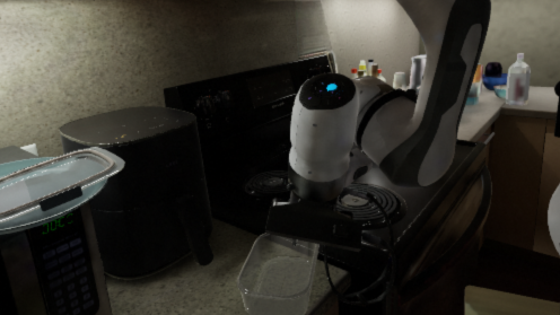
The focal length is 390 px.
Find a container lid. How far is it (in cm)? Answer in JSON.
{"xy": [63, 180], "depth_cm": 55.5}
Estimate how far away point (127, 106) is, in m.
1.03
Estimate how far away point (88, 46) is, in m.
0.93
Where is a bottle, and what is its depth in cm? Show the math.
Pixel: (519, 69)
Edges: (516, 104), (520, 53)
Apparent size = √((520 - 516)² + (104 - 53)²) = 51 px
True size ≈ 25.4 cm
Distance from the camera = focal length × true size / apparent size = 390 × 25.4 / 51 = 194.2 cm
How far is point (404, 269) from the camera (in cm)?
73.7
